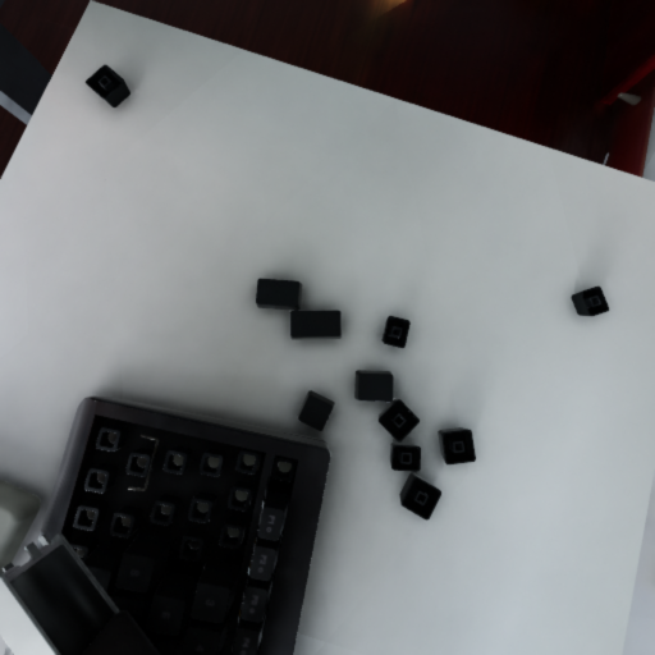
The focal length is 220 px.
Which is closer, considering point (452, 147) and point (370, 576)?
point (370, 576)

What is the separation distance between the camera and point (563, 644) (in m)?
0.128

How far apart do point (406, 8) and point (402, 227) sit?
5.379 ft

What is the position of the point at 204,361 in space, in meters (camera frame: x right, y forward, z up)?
(-0.075, 0.136, -0.021)

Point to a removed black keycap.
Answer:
[315,329]

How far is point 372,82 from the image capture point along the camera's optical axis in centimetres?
96.8

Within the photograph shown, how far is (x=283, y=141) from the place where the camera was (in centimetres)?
14.9

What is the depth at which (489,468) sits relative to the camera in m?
0.135

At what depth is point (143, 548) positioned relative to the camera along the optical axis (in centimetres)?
11.0

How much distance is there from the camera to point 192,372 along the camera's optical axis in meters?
0.135

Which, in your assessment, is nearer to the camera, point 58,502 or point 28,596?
point 28,596

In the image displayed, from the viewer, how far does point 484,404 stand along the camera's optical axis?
138mm

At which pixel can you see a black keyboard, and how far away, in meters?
[177, 526], 0.123 meters

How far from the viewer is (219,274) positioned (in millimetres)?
141

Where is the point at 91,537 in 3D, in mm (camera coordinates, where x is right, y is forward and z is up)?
(-128, 121, -114)

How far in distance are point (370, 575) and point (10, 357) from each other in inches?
9.73

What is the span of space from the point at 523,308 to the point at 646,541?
101.6cm

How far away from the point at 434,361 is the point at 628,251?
0.501 ft
